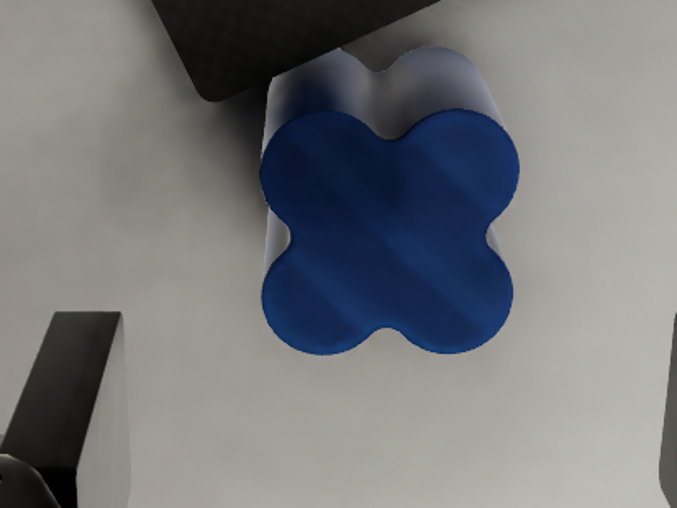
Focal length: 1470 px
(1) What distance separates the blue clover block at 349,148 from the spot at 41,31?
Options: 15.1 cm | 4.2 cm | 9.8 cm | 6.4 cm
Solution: 6.4 cm
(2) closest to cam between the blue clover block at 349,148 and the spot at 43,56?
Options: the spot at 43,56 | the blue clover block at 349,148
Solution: the blue clover block at 349,148
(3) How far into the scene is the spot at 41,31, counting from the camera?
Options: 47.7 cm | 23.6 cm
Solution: 23.6 cm
